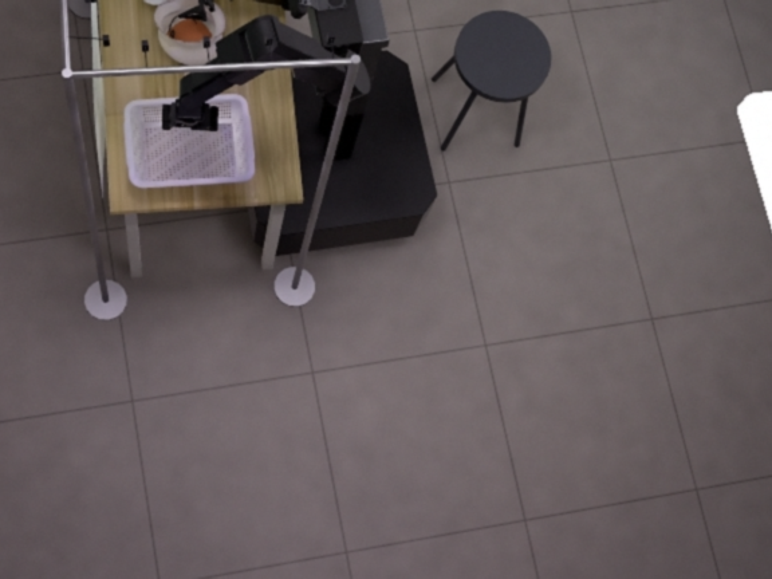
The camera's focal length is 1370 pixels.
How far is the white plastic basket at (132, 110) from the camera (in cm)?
381.3
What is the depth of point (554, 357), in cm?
467.5
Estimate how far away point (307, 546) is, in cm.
439.5
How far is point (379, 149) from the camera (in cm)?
456.6
